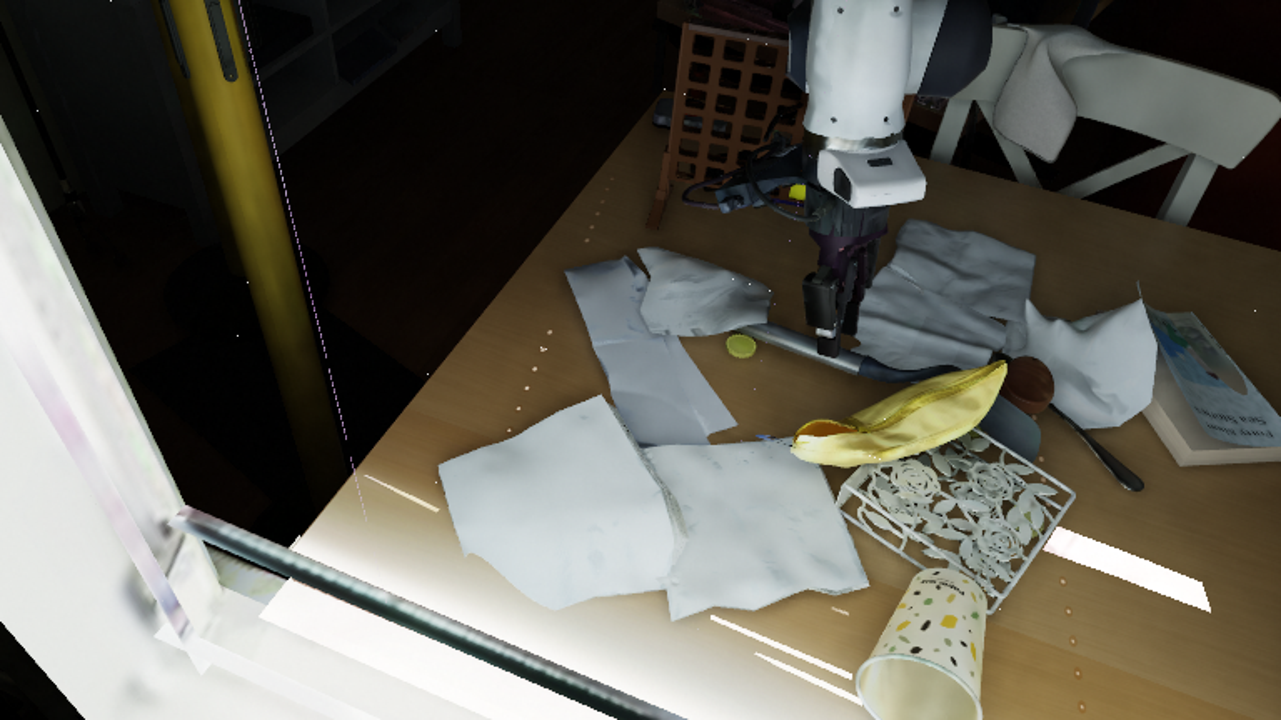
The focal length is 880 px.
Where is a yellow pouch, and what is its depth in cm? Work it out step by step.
Pixel: (953, 395)
Edge pixels: (800, 459), (998, 388)
Apparent span = √((998 - 800)² + (459 - 388)²) = 210 px
Actual span ≈ 18.8 cm
Distance = focal length × actual span / apparent span = 880 × 18.8 / 210 = 78.8 cm
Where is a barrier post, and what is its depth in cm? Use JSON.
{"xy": [236, 115], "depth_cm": 94.4}
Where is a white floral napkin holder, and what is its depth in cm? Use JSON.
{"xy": [919, 497], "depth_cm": 77.2}
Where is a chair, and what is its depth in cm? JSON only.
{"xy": [1156, 85], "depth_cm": 117.0}
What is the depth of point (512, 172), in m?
2.474
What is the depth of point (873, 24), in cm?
70.2
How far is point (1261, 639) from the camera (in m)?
0.744
